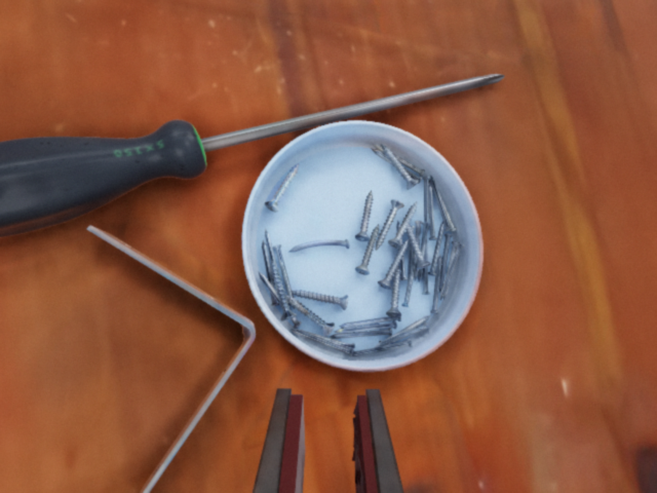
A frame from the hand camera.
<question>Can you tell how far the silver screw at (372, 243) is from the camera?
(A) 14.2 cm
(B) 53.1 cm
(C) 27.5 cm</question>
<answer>(A) 14.2 cm</answer>
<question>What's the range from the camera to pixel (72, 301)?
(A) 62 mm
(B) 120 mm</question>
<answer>(B) 120 mm</answer>
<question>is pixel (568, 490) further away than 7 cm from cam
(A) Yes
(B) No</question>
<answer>(A) Yes</answer>
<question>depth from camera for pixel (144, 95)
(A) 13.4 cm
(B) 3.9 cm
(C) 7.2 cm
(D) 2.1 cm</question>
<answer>(A) 13.4 cm</answer>
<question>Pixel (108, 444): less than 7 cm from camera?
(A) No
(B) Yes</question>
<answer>(A) No</answer>
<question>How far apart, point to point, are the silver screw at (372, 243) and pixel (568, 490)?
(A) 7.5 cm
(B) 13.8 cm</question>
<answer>(B) 13.8 cm</answer>
